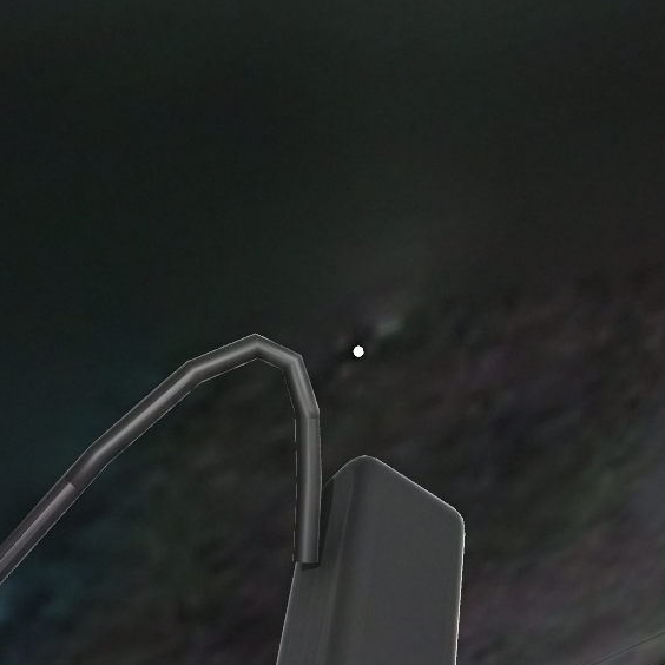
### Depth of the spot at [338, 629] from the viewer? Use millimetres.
about 331 millimetres

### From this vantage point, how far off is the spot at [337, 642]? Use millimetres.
about 328 millimetres

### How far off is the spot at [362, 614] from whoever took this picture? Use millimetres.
about 336 millimetres

